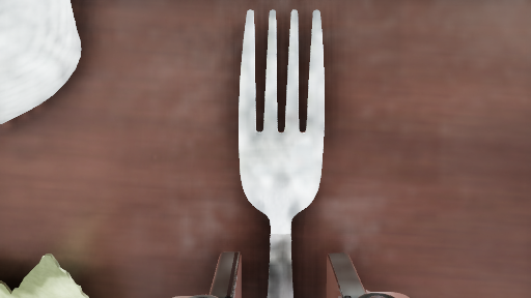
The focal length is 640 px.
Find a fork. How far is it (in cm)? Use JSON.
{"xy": [294, 157], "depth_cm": 20.1}
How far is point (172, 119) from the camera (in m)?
0.202
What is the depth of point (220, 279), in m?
0.177
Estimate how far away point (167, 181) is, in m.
0.206
